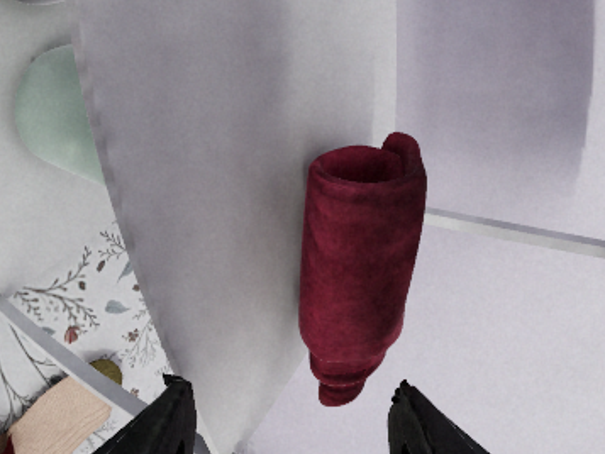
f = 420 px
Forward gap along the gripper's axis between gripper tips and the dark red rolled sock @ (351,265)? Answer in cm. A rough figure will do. 4 cm
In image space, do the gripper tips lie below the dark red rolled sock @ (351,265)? Yes
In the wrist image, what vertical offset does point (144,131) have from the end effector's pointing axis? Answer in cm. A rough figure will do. Up 6 cm
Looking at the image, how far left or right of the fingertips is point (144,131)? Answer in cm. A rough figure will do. Left 3 cm
